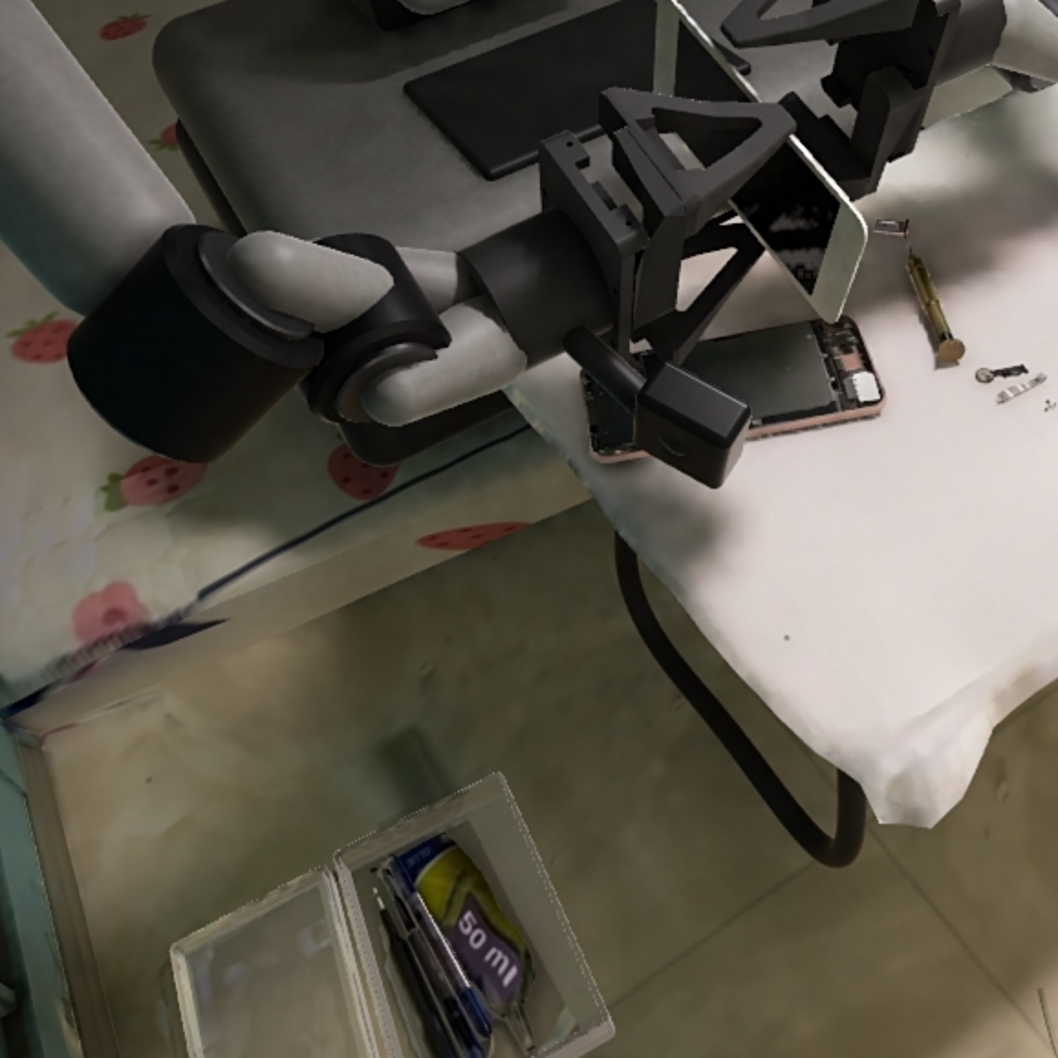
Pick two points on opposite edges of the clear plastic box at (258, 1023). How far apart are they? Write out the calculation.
Real size ~ 10.1 cm
Edge pixels: (186, 1042), (364, 998)
Size in pixels = sqrt((364 - 186)**2 + (1042 - 998)**2) = 183 px
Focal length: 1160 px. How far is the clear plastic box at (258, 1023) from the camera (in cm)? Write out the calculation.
Depth = focal length * real size / size in pixels = 1160 * 10.1 / 183 = 64.0 cm
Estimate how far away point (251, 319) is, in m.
0.369
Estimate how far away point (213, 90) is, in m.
0.860
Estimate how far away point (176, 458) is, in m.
0.384
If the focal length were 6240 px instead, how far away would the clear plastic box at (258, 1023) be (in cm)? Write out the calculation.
Depth = focal length * real size / size in pixels = 6240 * 10.1 / 183 = 344.4 cm
